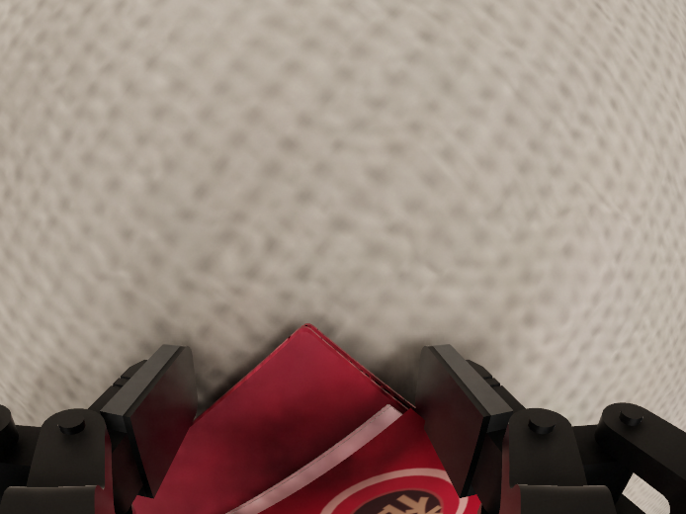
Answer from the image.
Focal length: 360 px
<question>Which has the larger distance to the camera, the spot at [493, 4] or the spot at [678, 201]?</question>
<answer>spot at [678, 201]</answer>
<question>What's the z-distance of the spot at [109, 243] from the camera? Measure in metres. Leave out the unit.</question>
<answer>0.084</answer>
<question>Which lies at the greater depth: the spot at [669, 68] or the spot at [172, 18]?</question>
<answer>spot at [669, 68]</answer>
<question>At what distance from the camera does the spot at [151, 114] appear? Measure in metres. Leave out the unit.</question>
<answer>0.078</answer>
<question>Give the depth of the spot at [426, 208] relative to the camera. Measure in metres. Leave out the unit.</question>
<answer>0.093</answer>
